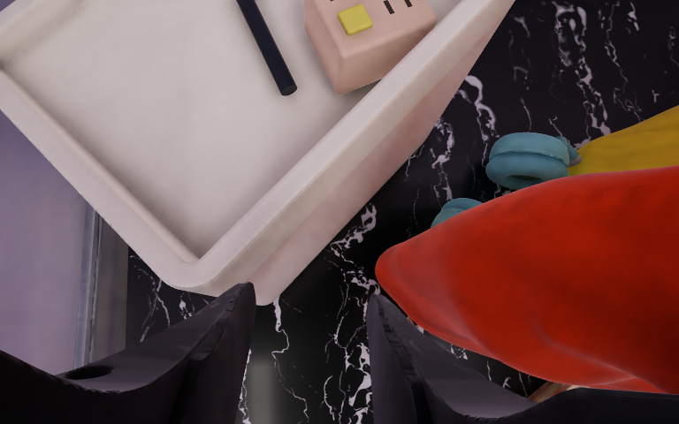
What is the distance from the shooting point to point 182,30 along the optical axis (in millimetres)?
264

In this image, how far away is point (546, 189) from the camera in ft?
0.608

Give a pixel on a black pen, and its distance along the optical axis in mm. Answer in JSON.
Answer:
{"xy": [245, 7], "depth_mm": 259}

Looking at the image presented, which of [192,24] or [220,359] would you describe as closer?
[220,359]

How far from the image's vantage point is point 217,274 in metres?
0.187

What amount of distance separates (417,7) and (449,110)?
307mm

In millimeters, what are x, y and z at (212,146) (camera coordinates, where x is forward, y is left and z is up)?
(249, 69, 36)

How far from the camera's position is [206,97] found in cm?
25.5

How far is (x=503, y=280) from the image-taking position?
198 mm

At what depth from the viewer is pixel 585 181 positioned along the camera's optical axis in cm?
16.6

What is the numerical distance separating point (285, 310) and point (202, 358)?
1.258 feet

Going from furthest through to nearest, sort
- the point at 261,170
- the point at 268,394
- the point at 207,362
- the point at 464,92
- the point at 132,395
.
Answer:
the point at 464,92 → the point at 268,394 → the point at 261,170 → the point at 207,362 → the point at 132,395

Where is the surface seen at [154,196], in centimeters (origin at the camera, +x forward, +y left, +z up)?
(24.1, 9.8, 0.8)

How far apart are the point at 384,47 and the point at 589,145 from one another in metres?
0.326

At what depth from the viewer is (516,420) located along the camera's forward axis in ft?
0.146

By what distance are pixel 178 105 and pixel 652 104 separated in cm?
54.2

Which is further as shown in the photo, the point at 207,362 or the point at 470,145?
the point at 470,145

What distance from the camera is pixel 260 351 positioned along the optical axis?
452 millimetres
